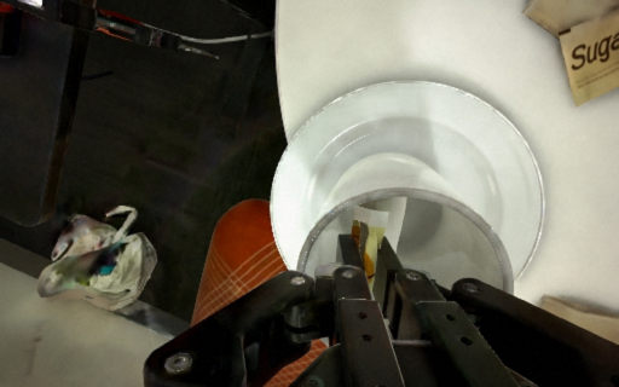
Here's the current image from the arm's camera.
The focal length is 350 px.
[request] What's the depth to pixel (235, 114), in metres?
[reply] 0.94 m.
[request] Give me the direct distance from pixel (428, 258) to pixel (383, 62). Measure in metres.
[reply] 0.14 m.
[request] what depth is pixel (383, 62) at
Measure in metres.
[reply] 0.24 m.
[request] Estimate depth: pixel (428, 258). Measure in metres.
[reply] 0.24 m.
